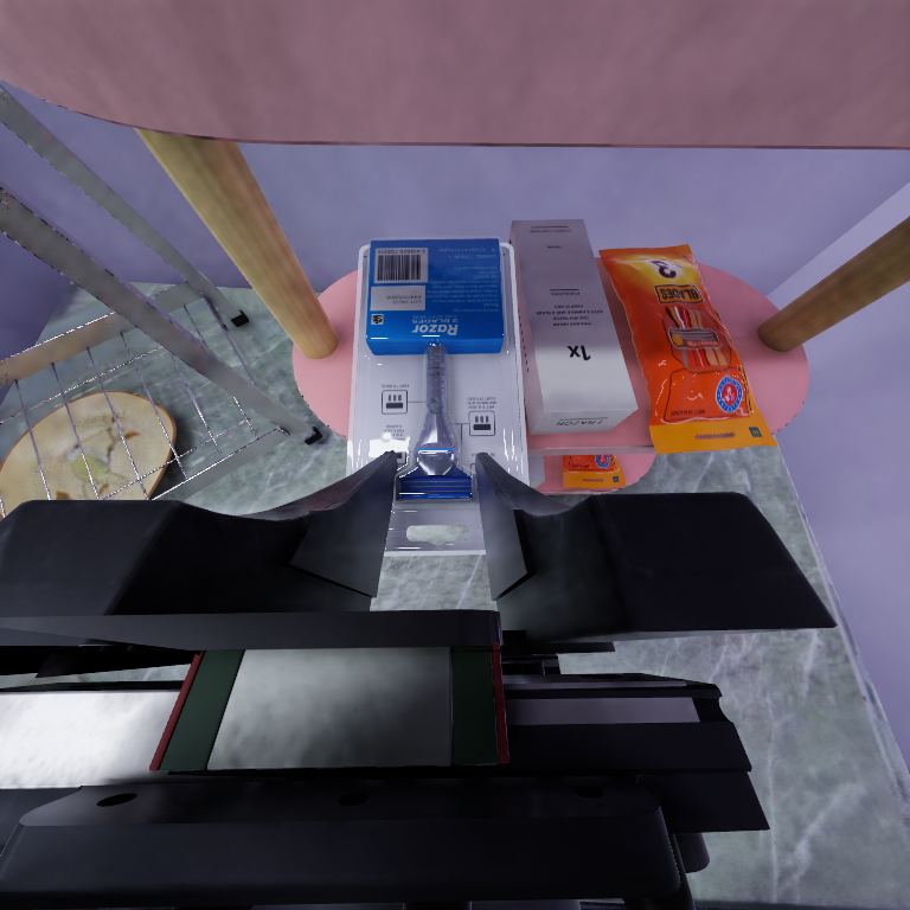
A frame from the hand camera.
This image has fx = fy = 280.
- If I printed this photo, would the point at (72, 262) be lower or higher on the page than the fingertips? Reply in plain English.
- The point at (72, 262) is higher in the photo.
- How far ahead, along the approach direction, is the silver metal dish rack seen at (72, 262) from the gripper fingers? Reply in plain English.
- Around 10.7 centimeters forward.
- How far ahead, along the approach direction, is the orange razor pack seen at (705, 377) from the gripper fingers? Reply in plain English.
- Around 6.3 centimeters forward.
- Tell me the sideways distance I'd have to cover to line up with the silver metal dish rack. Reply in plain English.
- 21.3 centimeters to the left, approximately.
